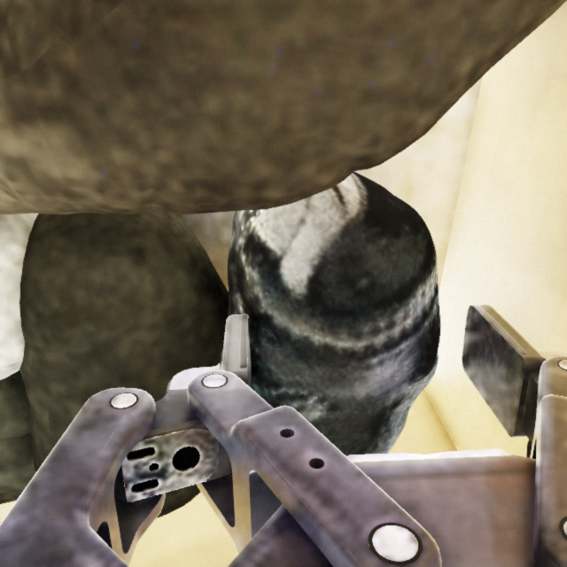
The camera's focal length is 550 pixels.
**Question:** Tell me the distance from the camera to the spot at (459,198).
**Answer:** 22.3 centimeters

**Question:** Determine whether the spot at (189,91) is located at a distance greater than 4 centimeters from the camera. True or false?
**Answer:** true

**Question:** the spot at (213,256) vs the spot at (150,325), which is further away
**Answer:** the spot at (213,256)

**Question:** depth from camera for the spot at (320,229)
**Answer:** 15.1 centimeters

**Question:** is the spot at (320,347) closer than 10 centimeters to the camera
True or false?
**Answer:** false

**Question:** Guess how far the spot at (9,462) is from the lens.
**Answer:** 18.1 centimeters

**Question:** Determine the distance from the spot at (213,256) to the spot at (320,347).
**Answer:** 6.9 centimeters

